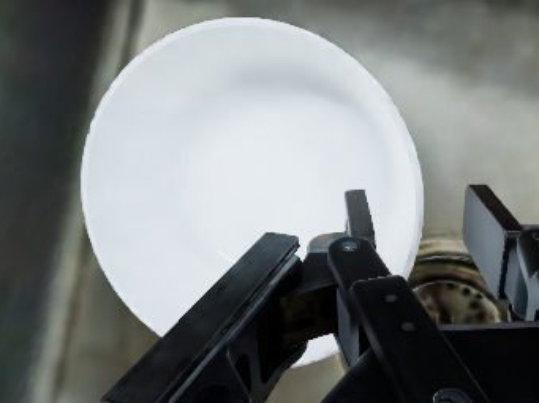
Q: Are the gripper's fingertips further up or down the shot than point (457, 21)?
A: Down
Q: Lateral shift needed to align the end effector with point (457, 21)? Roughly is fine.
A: Right 3 centimeters
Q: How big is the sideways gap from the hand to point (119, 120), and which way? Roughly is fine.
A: Left 12 centimeters
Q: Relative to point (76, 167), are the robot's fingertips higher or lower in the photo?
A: Lower
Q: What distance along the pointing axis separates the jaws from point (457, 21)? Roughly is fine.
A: 9 centimeters
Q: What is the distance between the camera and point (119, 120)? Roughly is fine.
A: 21 centimeters
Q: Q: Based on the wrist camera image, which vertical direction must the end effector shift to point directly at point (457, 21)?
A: Up
